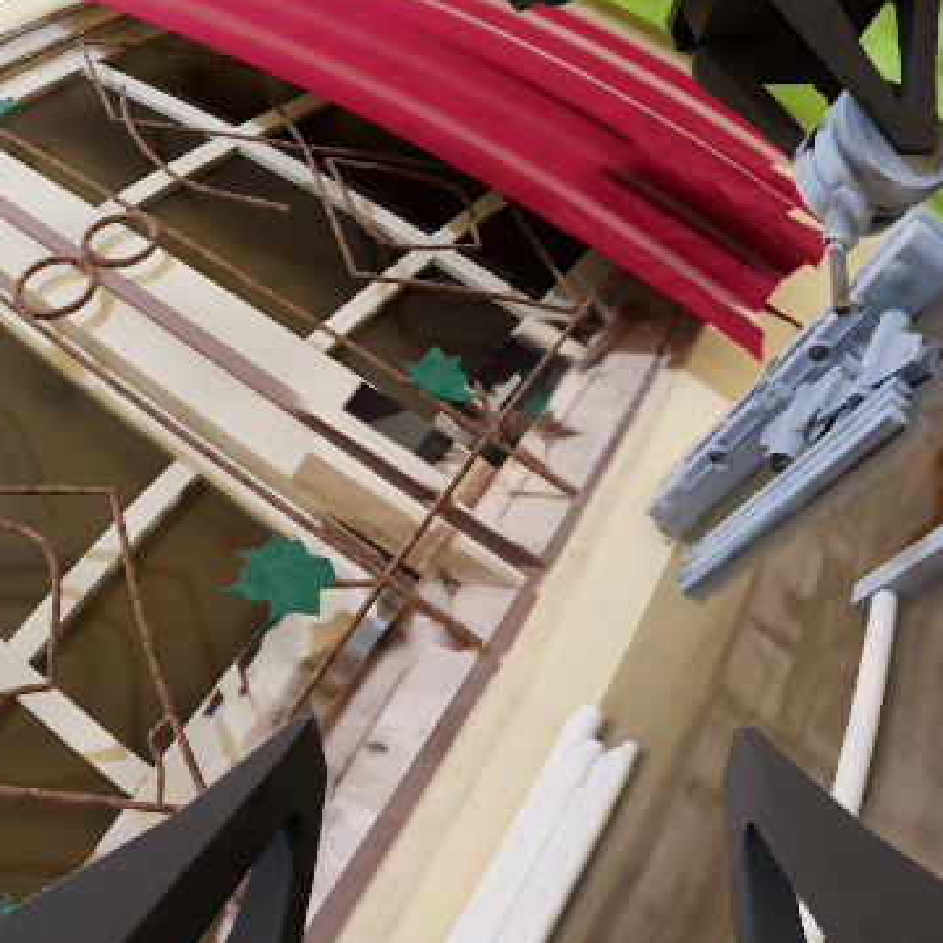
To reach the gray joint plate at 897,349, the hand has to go right.
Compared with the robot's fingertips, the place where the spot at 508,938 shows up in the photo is lower.
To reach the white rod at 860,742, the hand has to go right.
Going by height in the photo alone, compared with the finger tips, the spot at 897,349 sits higher.
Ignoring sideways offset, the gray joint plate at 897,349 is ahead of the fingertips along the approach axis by 368 mm.
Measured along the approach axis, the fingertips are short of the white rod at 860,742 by 103 mm.
